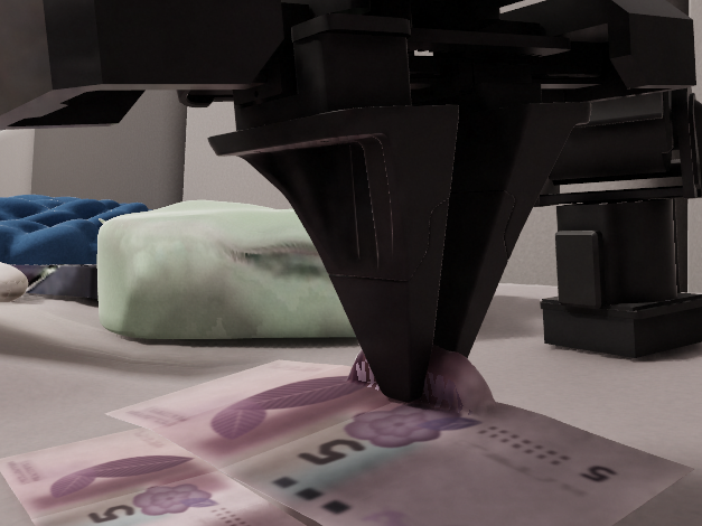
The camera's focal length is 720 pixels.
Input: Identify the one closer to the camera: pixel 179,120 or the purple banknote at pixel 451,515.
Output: purple banknote at pixel 451,515
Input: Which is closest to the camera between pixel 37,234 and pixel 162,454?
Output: pixel 162,454
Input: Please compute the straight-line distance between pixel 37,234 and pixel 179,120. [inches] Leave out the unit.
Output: 18.7
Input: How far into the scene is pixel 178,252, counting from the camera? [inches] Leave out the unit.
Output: 18.7
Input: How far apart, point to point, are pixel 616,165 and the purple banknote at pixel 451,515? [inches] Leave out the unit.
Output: 12.0
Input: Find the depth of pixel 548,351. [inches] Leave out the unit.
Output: 16.9
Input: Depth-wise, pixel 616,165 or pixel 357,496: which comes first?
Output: pixel 357,496
